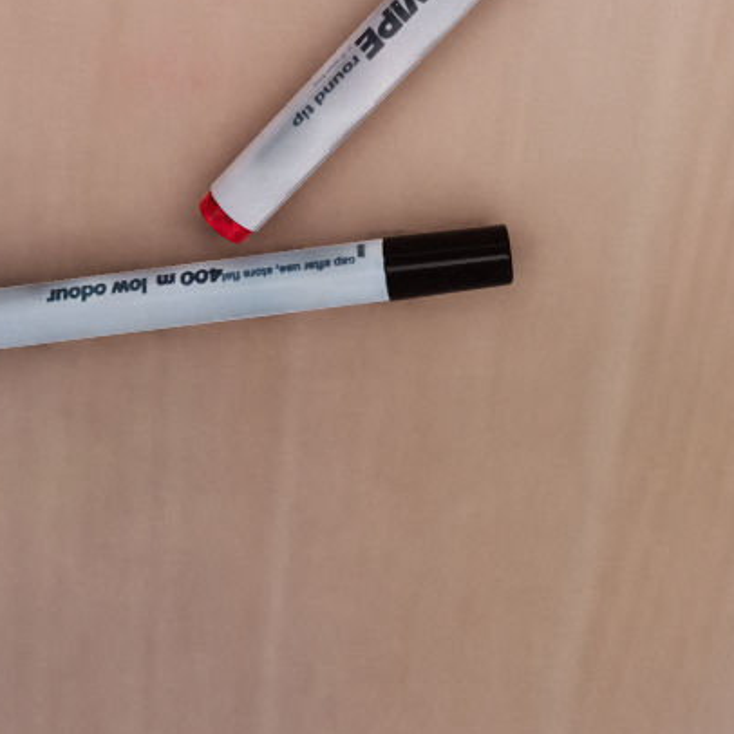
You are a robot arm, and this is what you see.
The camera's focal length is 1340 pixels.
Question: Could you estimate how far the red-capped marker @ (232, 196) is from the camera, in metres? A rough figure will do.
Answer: 0.32 metres

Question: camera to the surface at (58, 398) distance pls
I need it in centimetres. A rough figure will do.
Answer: 37 centimetres

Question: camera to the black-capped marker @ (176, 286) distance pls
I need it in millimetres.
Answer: 335 millimetres

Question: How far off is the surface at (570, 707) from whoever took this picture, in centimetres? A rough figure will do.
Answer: 40 centimetres

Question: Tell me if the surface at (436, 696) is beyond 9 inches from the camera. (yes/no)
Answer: yes

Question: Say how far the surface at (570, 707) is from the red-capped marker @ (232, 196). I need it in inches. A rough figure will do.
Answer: 7 inches

